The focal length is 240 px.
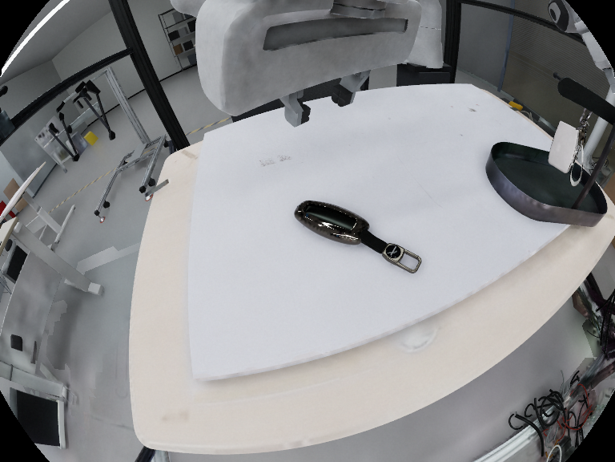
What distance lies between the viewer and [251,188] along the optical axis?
0.339 m

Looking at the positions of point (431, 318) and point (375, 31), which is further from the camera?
point (431, 318)

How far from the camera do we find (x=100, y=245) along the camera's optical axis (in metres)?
1.287

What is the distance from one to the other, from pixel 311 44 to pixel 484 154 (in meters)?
0.367

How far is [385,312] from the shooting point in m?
0.207

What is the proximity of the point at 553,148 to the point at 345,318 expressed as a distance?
1.213ft

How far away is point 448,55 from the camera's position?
120.3 cm

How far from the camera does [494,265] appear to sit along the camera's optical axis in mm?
209

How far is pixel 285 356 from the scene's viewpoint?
0.197 metres

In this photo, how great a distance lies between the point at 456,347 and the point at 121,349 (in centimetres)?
132.2

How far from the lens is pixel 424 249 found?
0.239 m

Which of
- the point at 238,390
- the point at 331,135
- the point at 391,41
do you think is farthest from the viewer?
the point at 331,135

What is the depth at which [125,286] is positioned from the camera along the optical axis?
1.038m

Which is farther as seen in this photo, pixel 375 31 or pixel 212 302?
pixel 212 302

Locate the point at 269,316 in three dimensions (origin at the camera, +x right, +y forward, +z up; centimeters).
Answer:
(-3.7, 22.3, -8.4)

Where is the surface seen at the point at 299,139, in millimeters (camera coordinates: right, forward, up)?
(-13, 400, 160)

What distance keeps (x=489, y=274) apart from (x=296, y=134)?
1.239ft
